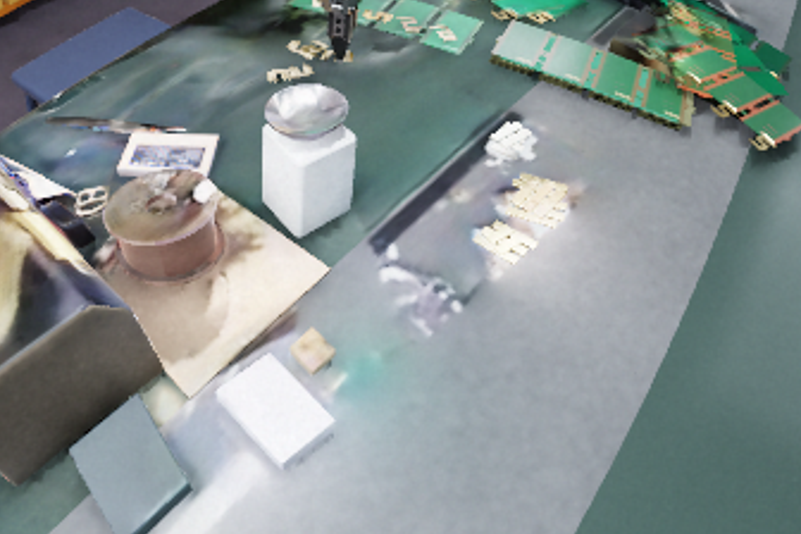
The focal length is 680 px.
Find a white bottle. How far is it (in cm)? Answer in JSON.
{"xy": [294, 182], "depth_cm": 42.9}
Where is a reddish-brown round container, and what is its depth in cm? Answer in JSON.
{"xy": [187, 230], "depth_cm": 40.4}
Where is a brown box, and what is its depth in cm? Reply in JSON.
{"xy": [5, 382], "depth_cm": 28.5}
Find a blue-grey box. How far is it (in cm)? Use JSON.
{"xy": [129, 454], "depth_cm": 34.4}
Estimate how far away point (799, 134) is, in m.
0.645
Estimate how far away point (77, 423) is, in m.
0.350
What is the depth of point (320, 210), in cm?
46.7
